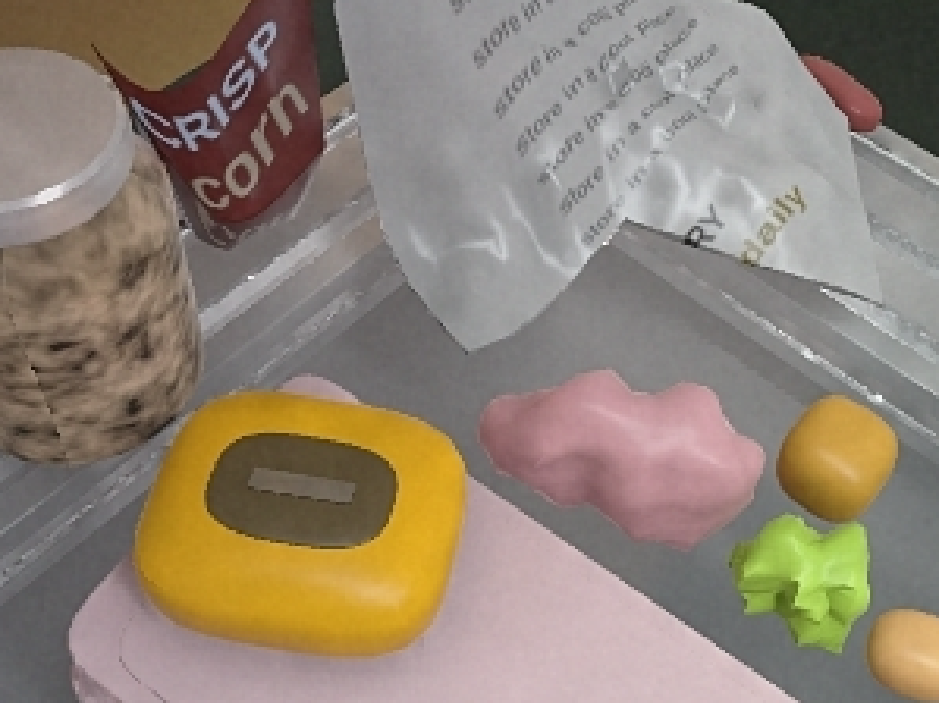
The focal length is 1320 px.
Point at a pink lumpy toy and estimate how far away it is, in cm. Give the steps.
Pixel: (588, 431)
Endpoints: (519, 395), (750, 501)
Size in the image = sqrt((750 - 519)^2 + (501 - 395)^2) = 254 px
Physical size: about 6.3 cm
Depth = focal length * physical size / size in the image = 1320 * 6.3 / 254 = 32.7 cm
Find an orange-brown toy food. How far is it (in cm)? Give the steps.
Pixel: (827, 444)
Endpoints: (803, 507), (869, 409)
Size in the image = sqrt((869 - 803)^2 + (507 - 409)^2) = 118 px
Physical size: about 3.1 cm
Depth = focal length * physical size / size in the image = 1320 * 3.1 / 118 = 34.7 cm
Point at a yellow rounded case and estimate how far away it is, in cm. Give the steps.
Pixel: (306, 513)
Endpoints: (147, 498), (458, 550)
Size in the image = sqrt((458 - 147)^2 + (550 - 498)^2) = 315 px
Physical size: about 6.7 cm
Depth = focal length * physical size / size in the image = 1320 * 6.7 / 315 = 28.1 cm
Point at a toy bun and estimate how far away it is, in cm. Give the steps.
Pixel: (937, 666)
Endpoints: (906, 696), (932, 615)
Size in the image = sqrt((932 - 906)^2 + (696 - 615)^2) = 85 px
Physical size: about 2.0 cm
Depth = focal length * physical size / size in the image = 1320 * 2.0 / 85 = 31.1 cm
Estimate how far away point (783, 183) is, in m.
0.400
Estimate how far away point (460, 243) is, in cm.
38.3
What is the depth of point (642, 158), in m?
0.399
